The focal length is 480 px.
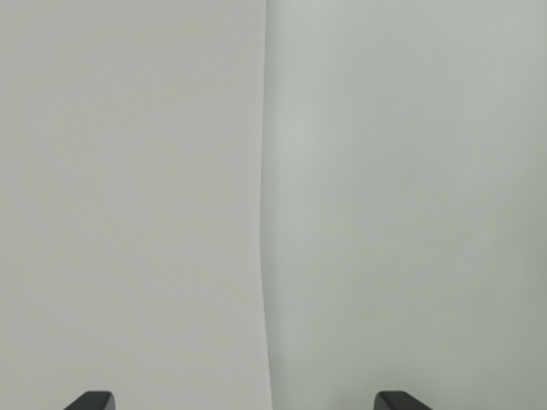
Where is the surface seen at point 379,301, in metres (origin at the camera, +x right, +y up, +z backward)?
(0.021, -0.020, -0.098)

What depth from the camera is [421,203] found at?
0.103 m

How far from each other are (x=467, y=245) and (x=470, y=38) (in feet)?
0.148

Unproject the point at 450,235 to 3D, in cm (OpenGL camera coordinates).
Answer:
(3.6, -0.7, -10.2)

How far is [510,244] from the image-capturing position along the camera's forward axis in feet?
0.339

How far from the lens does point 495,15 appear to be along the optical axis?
0.115m

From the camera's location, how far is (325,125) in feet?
0.343

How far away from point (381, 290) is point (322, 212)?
20 mm

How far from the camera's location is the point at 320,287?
97 mm

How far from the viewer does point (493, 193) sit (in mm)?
105

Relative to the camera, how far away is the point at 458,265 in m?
0.101

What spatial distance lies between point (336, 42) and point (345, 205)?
3.6 centimetres

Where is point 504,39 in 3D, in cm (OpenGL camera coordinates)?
(4.9, 3.5, -11.3)

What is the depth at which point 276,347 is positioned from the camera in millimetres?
93

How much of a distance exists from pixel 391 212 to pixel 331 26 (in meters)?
0.042

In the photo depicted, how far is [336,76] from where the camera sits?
0.107 m

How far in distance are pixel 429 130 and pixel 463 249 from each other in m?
0.026
